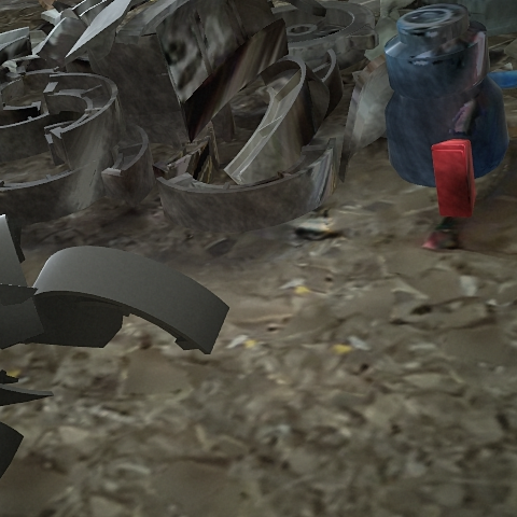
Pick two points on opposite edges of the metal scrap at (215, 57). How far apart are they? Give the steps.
True span ≈ 7.7 cm
Edge pixels: (173, 11), (242, 87)
Span in pixels = √((242 − 173)² + (87 − 11)²) = 103 px
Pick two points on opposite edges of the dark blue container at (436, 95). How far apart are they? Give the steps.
True span ≈ 7.0 cm
Edge pixels: (392, 95), (502, 95)
Span in pixels = 502 − 392 = 110 px
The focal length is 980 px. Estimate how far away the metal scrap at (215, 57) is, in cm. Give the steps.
Distance = focal length × true span / span in pixels = 980 × 7.7 / 103 = 73.3 cm
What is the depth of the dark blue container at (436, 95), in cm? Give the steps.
Distance = focal length × true span / span in pixels = 980 × 7.0 / 110 = 62.4 cm
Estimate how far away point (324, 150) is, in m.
0.674
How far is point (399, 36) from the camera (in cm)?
62.2
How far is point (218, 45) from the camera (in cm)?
73.6
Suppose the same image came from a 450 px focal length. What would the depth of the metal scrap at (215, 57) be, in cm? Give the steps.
Distance = focal length × true span / span in pixels = 450 × 7.7 / 103 = 33.6 cm
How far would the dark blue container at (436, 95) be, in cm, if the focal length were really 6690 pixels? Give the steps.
Distance = focal length × true span / span in pixels = 6690 × 7.0 / 110 = 425.7 cm
